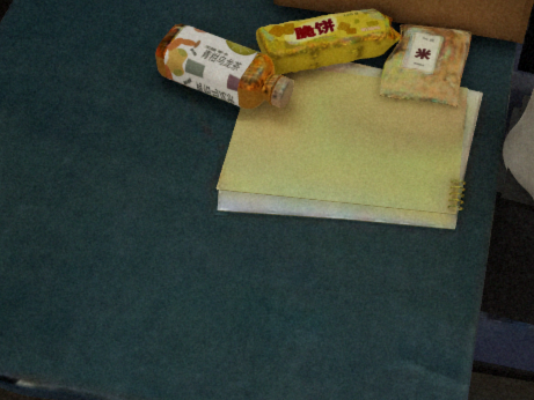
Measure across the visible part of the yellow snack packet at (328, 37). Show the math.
Real span ~ 6.8 cm
Edges: (324, 15), (333, 64)
Span in pixels = sqrt((333 - 324)**2 + (64 - 15)**2) = 50 px
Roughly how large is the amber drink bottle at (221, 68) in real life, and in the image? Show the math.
Real span ~ 16.3 cm
Edges: (158, 44), (273, 88)
Span in pixels = sqrt((273 - 158)**2 + (88 - 44)**2) = 123 px
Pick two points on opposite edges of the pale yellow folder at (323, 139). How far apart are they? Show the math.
Real span ~ 30.6 cm
Edges: (232, 132), (469, 151)
Span in pixels = sqrt((469 - 232)**2 + (151 - 132)**2) = 238 px
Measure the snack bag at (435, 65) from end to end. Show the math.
Real span ~ 10.5 cm
Edges: (386, 58), (463, 69)
Span in pixels = sqrt((463 - 386)**2 + (69 - 58)**2) = 78 px
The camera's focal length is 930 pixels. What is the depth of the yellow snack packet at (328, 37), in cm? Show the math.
Depth = focal length * real span / span in pixels = 930 * 6.8 / 50 = 126.5 cm
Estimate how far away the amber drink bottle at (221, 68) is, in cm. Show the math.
Depth = focal length * real span / span in pixels = 930 * 16.3 / 123 = 123.2 cm
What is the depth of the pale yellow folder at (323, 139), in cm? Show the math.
Depth = focal length * real span / span in pixels = 930 * 30.6 / 238 = 119.6 cm
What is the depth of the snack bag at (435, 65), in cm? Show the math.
Depth = focal length * real span / span in pixels = 930 * 10.5 / 78 = 125.2 cm
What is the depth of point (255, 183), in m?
1.158
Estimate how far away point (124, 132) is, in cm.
119.5
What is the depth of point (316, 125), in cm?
121.7
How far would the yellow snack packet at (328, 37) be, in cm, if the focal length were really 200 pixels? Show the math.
Depth = focal length * real span / span in pixels = 200 * 6.8 / 50 = 27.2 cm
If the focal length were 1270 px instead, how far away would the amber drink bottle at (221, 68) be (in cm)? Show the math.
Depth = focal length * real span / span in pixels = 1270 * 16.3 / 123 = 168.3 cm
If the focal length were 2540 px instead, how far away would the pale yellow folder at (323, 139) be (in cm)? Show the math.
Depth = focal length * real span / span in pixels = 2540 * 30.6 / 238 = 326.6 cm
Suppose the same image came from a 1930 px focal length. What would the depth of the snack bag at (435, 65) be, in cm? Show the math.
Depth = focal length * real span / span in pixels = 1930 * 10.5 / 78 = 259.8 cm
